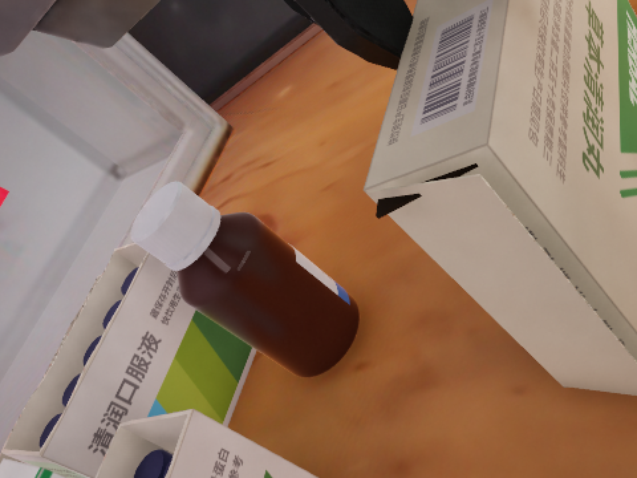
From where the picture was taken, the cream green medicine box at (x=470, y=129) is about 4.9 inches away.
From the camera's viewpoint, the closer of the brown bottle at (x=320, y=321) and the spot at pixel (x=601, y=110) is the spot at pixel (x=601, y=110).
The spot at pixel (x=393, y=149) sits 5.5 inches from the camera.
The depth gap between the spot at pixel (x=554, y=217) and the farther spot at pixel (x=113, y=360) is 5.0 inches.
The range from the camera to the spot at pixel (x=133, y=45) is 18.4 inches.
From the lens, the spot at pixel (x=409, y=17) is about 6.8 inches away.
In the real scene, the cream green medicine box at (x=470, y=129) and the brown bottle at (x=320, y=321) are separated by 5.6 inches, point to point.
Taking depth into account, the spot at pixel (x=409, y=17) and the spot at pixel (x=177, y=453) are 5.4 inches apart.
